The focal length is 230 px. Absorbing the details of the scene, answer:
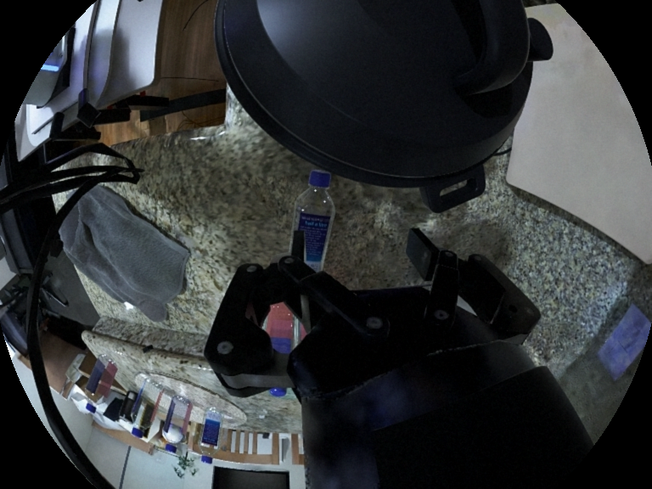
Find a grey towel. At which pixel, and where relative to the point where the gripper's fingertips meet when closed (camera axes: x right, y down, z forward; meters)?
(124,248), offset (-0.427, 0.014, 0.170)

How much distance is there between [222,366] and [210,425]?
26.48 inches

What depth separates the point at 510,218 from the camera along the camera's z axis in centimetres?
42.9

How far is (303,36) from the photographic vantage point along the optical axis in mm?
82

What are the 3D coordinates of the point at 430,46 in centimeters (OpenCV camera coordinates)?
(5.5, -10.4, 8.0)

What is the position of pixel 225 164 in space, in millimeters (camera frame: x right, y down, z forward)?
(-162, -130, 334)

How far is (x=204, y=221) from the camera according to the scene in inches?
14.76

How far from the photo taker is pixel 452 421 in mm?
24

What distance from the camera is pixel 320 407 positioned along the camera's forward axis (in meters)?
0.045

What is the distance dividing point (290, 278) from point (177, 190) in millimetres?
360

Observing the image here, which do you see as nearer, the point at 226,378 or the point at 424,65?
the point at 226,378

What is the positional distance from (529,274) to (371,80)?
53.6 cm

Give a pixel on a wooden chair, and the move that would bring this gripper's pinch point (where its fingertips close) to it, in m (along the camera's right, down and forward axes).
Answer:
(255, 459), offset (-0.356, 1.021, 0.545)

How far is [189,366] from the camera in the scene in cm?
41.1

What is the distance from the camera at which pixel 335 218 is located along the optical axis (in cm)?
39.7

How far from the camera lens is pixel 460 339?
0.068 metres

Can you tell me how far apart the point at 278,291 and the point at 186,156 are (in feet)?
1.104

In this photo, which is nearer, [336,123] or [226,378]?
[226,378]

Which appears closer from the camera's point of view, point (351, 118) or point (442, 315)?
point (442, 315)
